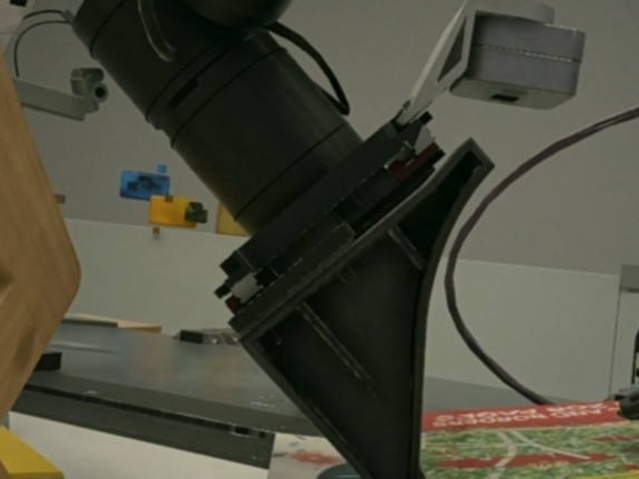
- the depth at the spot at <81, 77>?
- 134.6 cm
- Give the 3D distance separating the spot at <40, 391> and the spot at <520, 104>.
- 48.7 cm
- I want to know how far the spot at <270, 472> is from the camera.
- 37.4 cm
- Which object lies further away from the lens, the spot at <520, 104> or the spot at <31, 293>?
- the spot at <520, 104>
